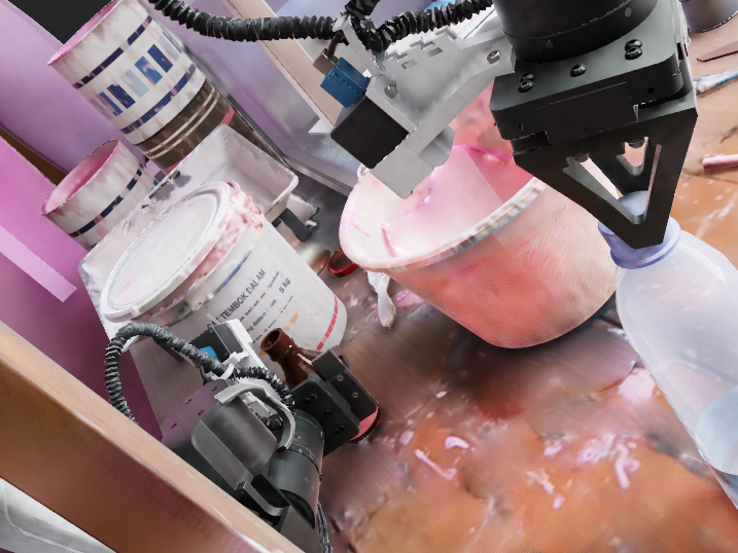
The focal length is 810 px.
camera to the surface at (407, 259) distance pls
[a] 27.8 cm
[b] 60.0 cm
b
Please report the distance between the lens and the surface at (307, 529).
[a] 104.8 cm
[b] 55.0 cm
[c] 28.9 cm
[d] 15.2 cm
b
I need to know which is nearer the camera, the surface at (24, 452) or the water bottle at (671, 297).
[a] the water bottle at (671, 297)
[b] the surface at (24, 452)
b
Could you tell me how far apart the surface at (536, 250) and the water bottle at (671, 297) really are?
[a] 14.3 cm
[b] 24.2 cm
b
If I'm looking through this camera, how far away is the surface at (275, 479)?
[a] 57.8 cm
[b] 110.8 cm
a
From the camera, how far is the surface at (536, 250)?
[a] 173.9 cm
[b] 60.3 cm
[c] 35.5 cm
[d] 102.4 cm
b
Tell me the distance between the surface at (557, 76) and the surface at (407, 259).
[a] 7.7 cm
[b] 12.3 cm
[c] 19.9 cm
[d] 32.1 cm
d
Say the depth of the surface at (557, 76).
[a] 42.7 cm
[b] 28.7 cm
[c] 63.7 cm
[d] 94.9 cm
b
